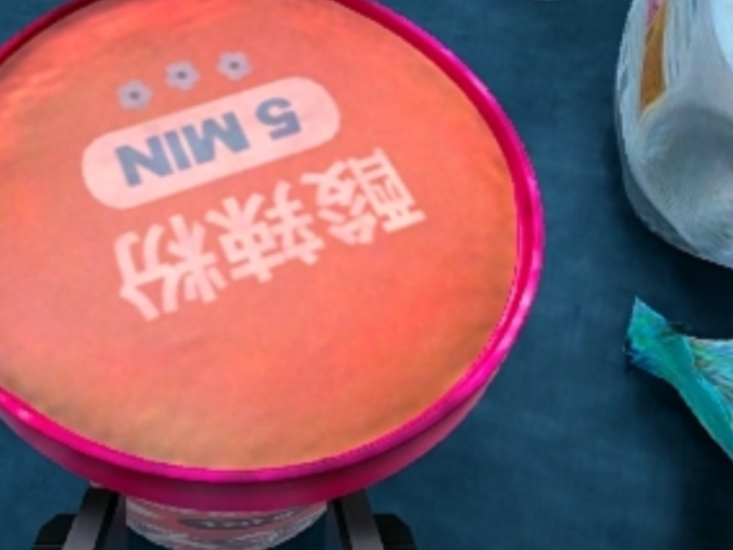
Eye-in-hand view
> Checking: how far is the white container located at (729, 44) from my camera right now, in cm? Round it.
26 cm.
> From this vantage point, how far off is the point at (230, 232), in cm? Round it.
17 cm.
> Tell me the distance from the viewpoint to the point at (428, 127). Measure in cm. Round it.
19 cm.
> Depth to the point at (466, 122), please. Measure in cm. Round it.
20 cm.
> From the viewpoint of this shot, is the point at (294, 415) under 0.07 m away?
No.
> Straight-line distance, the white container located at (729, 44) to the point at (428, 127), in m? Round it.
0.11 m.
